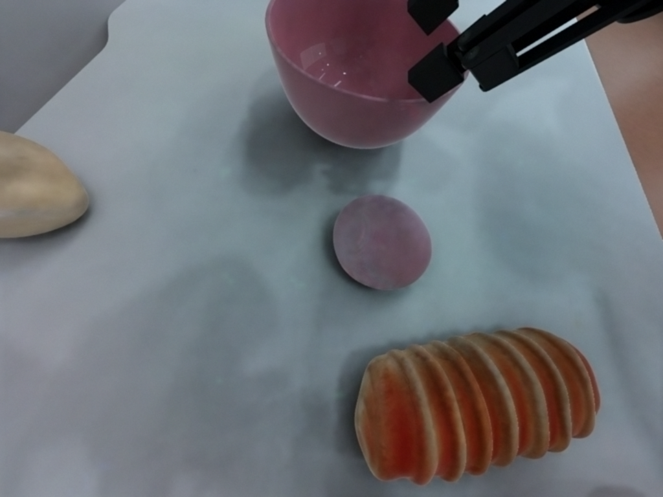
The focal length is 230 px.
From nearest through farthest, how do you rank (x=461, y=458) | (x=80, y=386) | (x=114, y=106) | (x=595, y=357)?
1. (x=461, y=458)
2. (x=80, y=386)
3. (x=595, y=357)
4. (x=114, y=106)

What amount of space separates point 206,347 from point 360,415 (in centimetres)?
9.8

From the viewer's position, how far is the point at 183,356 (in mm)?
141

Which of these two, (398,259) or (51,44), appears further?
(51,44)

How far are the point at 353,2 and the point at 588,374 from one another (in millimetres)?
318

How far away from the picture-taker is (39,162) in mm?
134

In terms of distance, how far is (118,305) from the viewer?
0.146 m

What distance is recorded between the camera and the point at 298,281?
16.7cm

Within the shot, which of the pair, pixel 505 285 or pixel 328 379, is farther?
pixel 505 285

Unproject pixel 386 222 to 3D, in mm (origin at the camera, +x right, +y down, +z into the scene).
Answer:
(33, -15, 139)

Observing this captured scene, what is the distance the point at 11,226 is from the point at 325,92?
19.3 cm

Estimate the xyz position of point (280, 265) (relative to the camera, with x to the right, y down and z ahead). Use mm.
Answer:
(-37, 12, 170)

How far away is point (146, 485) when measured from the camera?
0.118 metres

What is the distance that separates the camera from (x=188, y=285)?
15.6 centimetres

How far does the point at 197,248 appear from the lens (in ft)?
0.545

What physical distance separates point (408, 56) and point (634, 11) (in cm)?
18.8

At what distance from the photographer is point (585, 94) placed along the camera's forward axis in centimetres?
31.3

